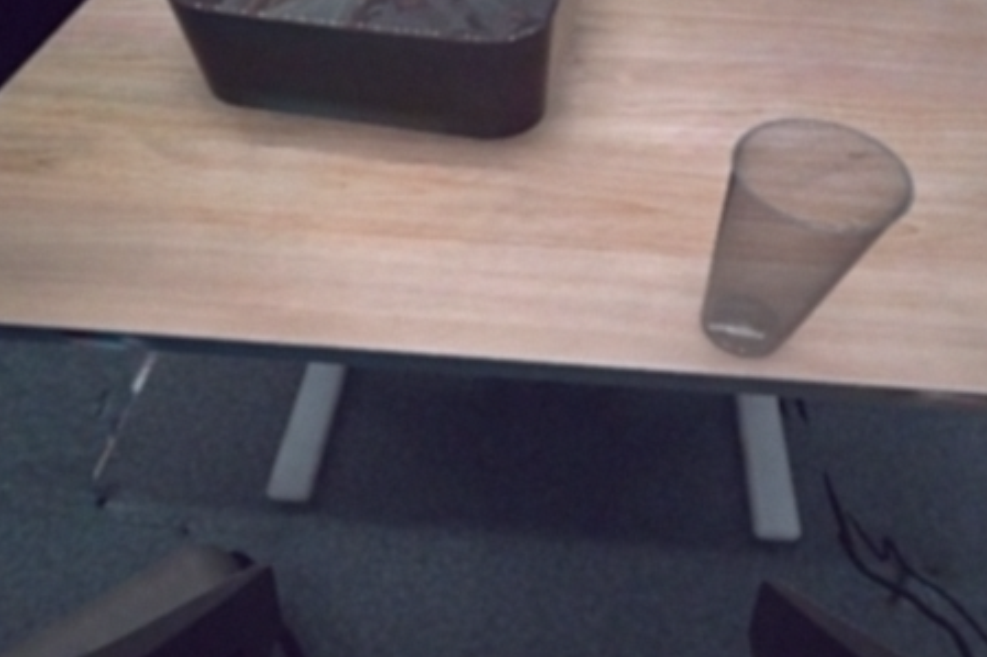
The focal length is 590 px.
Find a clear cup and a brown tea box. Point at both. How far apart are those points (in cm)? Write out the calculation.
Clear cup: pixel (805, 198), depth ≈ 28.0 cm
Brown tea box: pixel (258, 62), depth ≈ 38.4 cm
Offset across the image ≈ 32.8 cm
Depth offset = 38.4 − 28.0 = 10.4 cm
Straight-line distance = √(offset across the image² + depth offset²) = √(32.8² + 10.4²) = 34.4 cm
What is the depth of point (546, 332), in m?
0.313
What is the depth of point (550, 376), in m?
0.314
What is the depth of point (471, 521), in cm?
90.5
